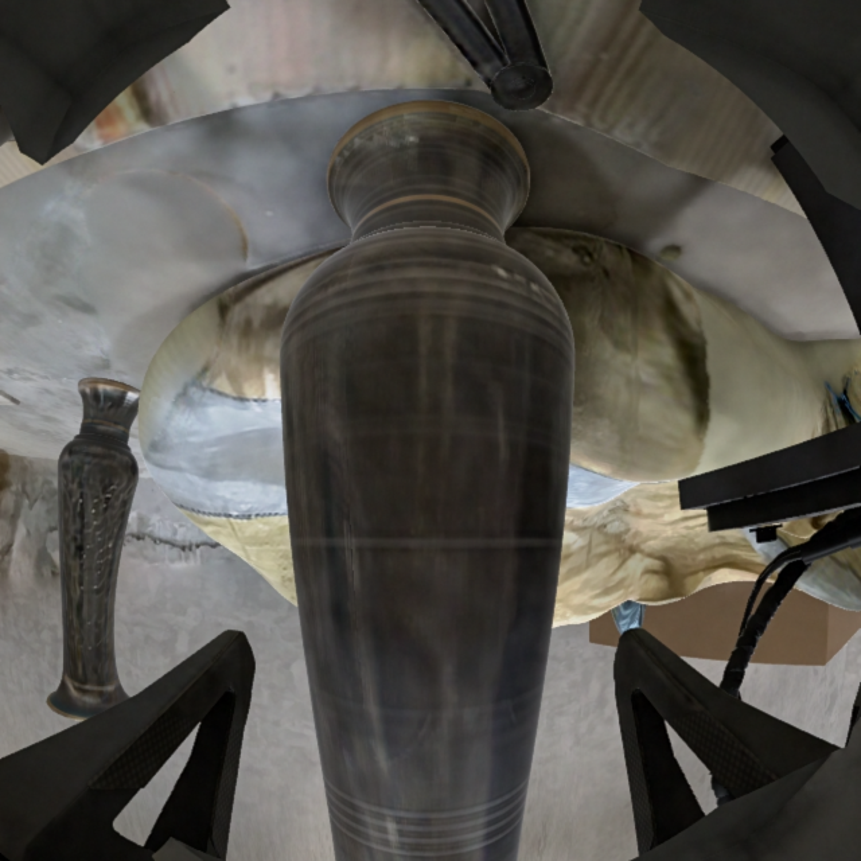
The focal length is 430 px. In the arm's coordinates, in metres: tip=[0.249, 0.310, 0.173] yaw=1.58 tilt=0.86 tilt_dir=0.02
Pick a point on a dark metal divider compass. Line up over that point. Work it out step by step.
Dark metal divider compass: pixel (532, 84)
Spot straight below the gripper: (434, 278)
Gap right in the picture ≈ 0.031 m
Gap up in the picture ≈ 0.037 m
Picture right, in the arm's axes = (cos(yaw), sin(yaw)) = (cos(1.58), sin(1.58)) = (-0.009, 1.000)
Picture up, in the arm's axes = (-sin(yaw), cos(yaw)) = (-1.000, -0.009)
Move = gap right × picture right + gap up × picture up = 0.031 × (-0.009, 1.000) + 0.037 × (-1.000, -0.009) = (-0.037, 0.031) m
New position = tip + move = (0.249, 0.310) + (-0.037, 0.031) = (0.212, 0.341) m
Length of the move = √((-0.037)² + 0.031²) = 0.048 m
Lined up already (within 0.02 m)? 0.048 ≥ 0.02, so no
